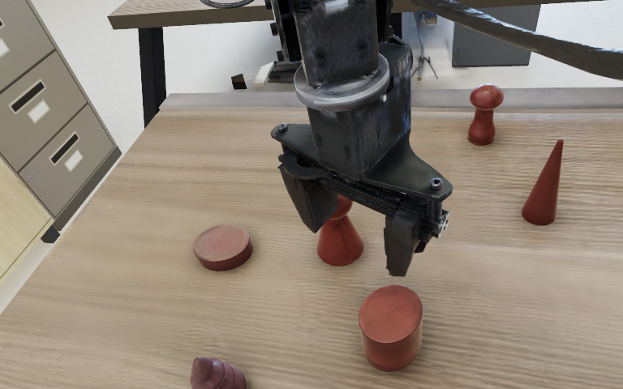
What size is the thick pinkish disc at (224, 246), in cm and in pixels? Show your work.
Physical span ≈ 4.6 cm
Edge pixels: (197, 260), (248, 235)
Span in the image = sqrt((248 - 197)^2 + (260 - 235)^2) = 57 px
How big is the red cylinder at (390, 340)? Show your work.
Physical span ≈ 5.4 cm
Edge pixels: (390, 285), (390, 371)
Span in the image = 371 - 285 = 86 px
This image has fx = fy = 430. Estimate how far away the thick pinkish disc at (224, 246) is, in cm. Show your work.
Distance = focal length * physical span / span in the image = 430 * 4.6 / 57 = 34.7 cm
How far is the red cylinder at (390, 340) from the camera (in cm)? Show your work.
Distance = focal length * physical span / span in the image = 430 * 5.4 / 86 = 27.0 cm
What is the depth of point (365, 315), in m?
0.264
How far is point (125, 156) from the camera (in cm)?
49.5
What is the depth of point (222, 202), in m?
0.414
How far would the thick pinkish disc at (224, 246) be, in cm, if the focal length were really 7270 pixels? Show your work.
Distance = focal length * physical span / span in the image = 7270 * 4.6 / 57 = 586.7 cm
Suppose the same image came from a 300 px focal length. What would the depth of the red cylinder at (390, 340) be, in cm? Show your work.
Distance = focal length * physical span / span in the image = 300 * 5.4 / 86 = 18.8 cm
